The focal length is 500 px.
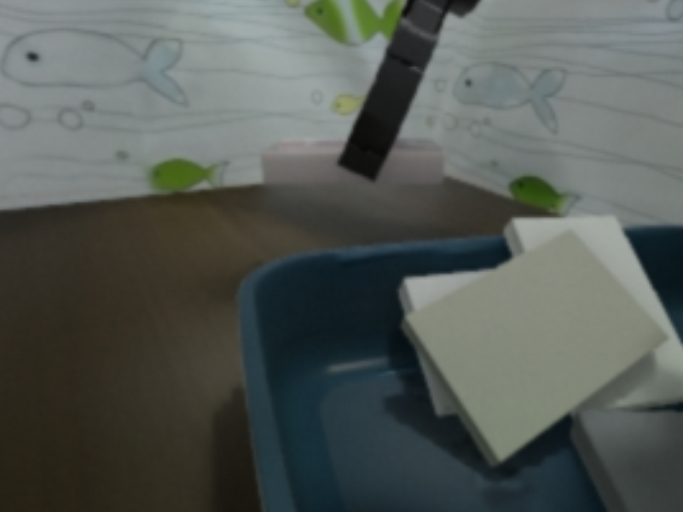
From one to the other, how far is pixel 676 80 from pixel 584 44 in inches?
4.26

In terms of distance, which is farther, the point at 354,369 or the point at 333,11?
the point at 333,11

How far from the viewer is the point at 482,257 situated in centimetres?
30.2

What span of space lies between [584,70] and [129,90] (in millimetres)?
499

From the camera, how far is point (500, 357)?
9.21 inches

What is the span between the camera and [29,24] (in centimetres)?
49.7

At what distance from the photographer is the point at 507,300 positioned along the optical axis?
24.9 cm

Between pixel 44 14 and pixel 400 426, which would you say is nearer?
pixel 400 426

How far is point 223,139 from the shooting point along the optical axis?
2.044 ft

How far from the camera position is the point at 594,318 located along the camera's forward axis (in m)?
0.248

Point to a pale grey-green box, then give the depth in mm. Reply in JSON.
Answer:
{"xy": [492, 341], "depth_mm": 238}

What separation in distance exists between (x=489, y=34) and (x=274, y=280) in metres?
0.483

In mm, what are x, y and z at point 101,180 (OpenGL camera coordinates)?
(-265, 86, -578)

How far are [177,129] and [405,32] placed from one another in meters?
0.393

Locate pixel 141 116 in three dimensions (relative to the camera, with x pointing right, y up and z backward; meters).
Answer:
(-0.220, 0.158, -0.571)

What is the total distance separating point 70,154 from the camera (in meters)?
0.554

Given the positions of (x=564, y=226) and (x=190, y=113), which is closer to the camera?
(x=564, y=226)

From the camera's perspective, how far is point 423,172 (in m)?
0.321
